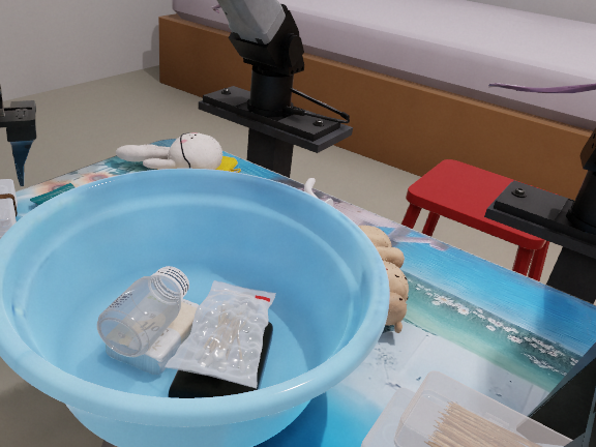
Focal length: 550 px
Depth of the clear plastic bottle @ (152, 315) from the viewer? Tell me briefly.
Maybe 37.1 cm.
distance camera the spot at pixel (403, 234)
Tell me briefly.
Somewhere near 60.6 cm.
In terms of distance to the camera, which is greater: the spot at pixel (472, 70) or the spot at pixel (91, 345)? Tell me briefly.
The spot at pixel (472, 70) is more distant.
